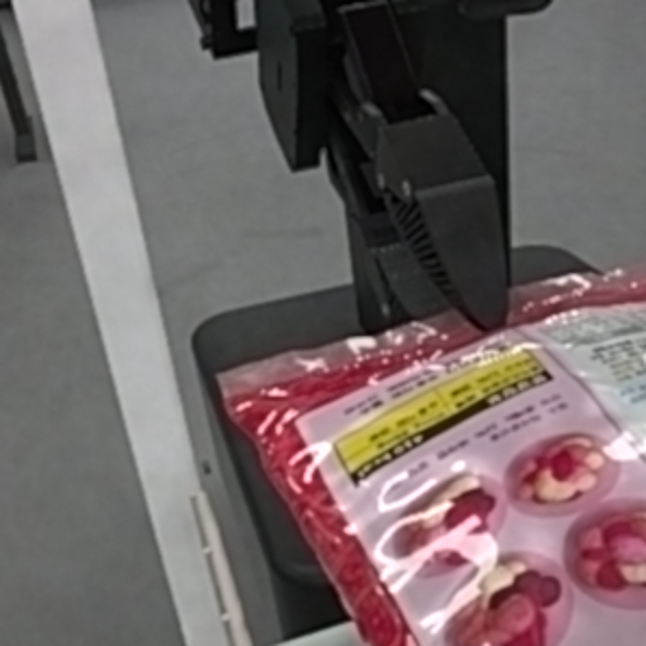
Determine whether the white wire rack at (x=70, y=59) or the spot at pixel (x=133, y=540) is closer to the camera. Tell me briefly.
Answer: The white wire rack at (x=70, y=59), it seems.
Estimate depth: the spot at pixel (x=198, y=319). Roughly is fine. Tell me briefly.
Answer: The spot at pixel (x=198, y=319) sits about 2.0 m away.
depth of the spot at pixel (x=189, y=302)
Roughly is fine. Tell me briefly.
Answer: I'd estimate 2.1 m.
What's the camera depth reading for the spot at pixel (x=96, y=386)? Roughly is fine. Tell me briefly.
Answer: Roughly 1.8 m.
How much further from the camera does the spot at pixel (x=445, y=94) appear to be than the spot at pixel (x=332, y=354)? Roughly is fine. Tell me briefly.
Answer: Just about 0.6 m.
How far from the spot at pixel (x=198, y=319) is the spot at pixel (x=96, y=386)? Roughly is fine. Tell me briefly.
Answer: Somewhere around 0.3 m.
